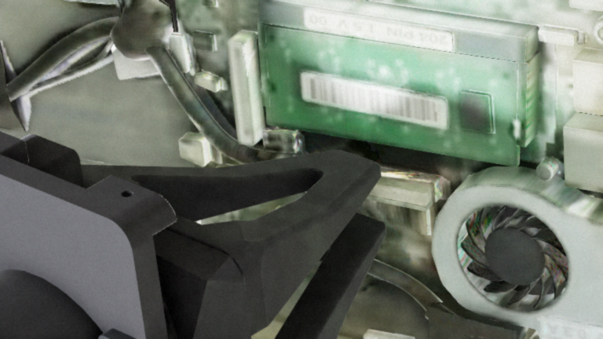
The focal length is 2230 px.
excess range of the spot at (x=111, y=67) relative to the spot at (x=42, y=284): 5.4 inches.
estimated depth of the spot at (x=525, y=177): 21.4 inches.
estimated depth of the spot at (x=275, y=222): 19.3 inches.
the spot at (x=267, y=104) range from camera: 22.4 inches.
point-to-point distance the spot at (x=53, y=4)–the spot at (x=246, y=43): 2.7 inches.
